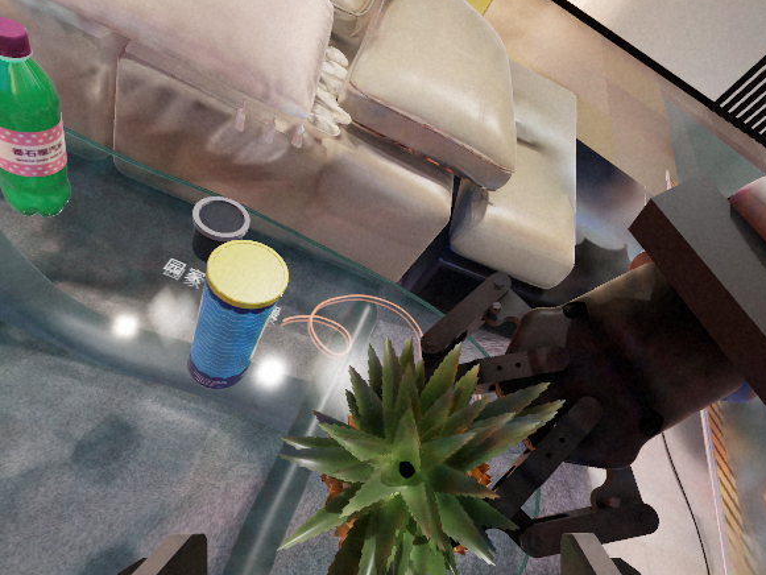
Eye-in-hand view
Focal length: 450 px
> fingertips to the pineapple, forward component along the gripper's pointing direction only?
Still 5 centimetres.
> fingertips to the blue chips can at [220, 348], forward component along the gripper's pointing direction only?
Still 34 centimetres.
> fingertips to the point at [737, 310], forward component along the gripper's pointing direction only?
Still 5 centimetres.
